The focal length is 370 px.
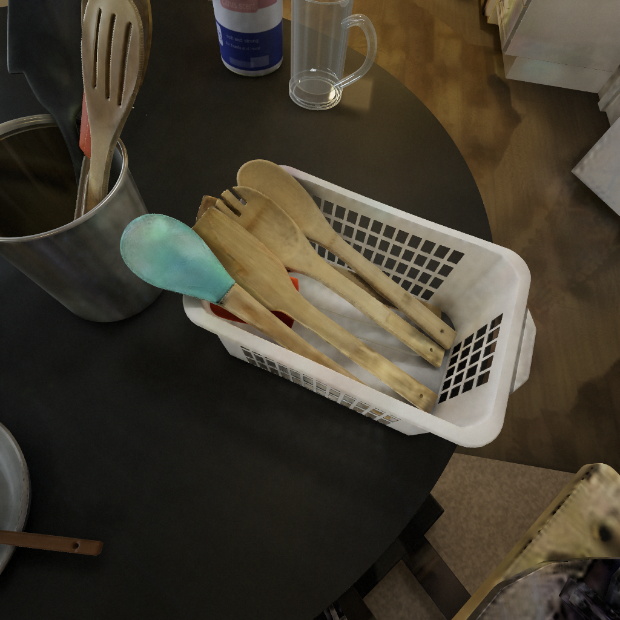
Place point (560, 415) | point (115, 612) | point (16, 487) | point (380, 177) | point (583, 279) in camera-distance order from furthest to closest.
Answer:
point (583, 279), point (560, 415), point (380, 177), point (16, 487), point (115, 612)

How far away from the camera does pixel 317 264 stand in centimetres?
36.0

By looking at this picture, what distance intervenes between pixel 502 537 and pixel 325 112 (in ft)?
3.79

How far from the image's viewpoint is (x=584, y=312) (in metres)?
1.35

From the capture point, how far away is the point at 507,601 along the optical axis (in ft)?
1.10

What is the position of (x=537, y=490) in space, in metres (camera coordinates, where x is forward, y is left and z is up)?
(1.072, -0.668, -0.528)

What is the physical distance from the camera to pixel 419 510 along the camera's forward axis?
37.60 inches

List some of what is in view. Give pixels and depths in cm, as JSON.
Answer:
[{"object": "clear mug", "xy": [325, 67], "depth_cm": 54.7}, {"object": "teal utensil", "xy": [174, 255], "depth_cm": 29.3}, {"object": "wooden spatula", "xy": [263, 278], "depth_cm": 33.0}, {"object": "wooden spoon", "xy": [288, 197], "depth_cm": 37.3}, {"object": "slotted wooden utensil", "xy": [97, 40], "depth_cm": 27.8}]

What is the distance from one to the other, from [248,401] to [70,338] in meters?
0.21

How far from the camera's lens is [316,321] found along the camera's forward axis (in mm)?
347

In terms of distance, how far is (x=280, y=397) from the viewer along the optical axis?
39.4 centimetres

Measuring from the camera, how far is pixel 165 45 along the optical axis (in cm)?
66.1

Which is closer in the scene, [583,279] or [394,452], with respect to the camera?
[394,452]

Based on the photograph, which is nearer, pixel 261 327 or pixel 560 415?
pixel 261 327

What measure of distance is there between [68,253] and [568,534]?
1.792ft

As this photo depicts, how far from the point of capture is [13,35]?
0.32 metres

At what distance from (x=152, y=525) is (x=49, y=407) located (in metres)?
0.16

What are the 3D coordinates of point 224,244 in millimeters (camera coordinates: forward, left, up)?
(318, 74, 57)
